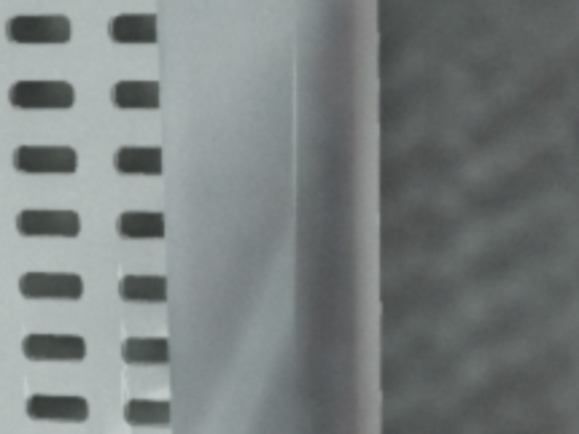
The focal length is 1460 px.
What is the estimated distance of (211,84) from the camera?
10.4 centimetres

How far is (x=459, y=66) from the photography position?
21.0 cm

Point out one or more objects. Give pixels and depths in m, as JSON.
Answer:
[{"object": "white plastic basket", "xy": [257, 36], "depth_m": 0.103}]

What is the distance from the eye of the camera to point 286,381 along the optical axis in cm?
10.6

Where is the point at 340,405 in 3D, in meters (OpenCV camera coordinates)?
(0.004, 0.014, 0.107)

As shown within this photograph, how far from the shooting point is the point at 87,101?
215mm

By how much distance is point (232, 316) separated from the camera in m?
0.11

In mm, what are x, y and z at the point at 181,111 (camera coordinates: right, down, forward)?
(-8, -7, 105)

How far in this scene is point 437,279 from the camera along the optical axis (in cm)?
21.5

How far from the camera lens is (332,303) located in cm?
10.5

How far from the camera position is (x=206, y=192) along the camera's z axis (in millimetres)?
106

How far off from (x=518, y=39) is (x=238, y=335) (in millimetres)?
112
